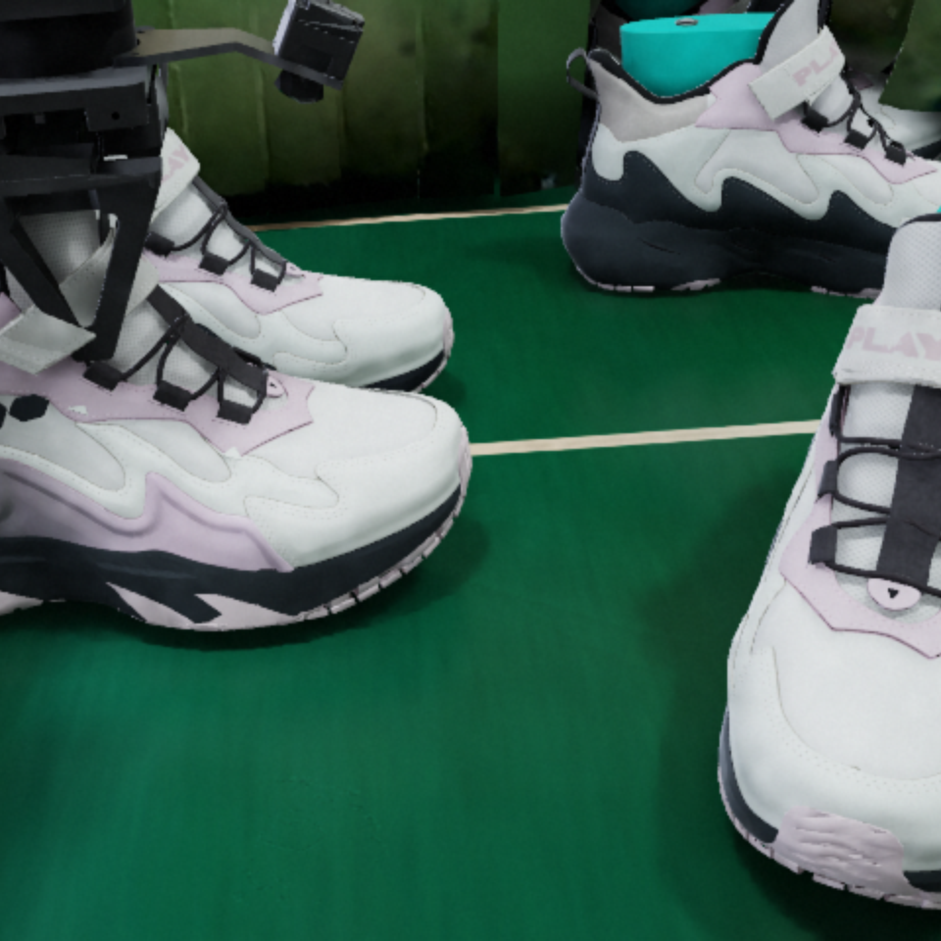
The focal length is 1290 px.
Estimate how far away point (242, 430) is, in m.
0.49
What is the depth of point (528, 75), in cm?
80.7
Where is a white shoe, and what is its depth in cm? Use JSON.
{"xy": [885, 569], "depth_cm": 39.1}
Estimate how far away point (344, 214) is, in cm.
89.2
